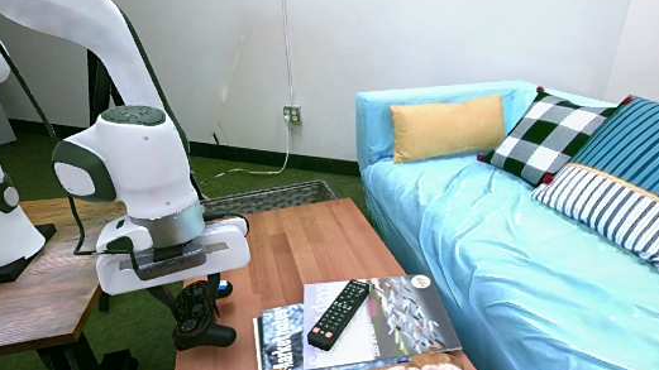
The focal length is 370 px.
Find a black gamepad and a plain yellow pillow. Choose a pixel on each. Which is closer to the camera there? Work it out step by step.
Black gamepad: pixel (200, 330), depth ≈ 57.5 cm
Plain yellow pillow: pixel (478, 115), depth ≈ 151.2 cm
Comparison: 57.5 < 151.2
Closer to the camera: black gamepad
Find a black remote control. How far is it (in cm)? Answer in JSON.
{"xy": [333, 325], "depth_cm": 63.1}
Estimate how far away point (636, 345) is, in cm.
67.8
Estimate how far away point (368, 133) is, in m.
1.472
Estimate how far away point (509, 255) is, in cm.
92.3
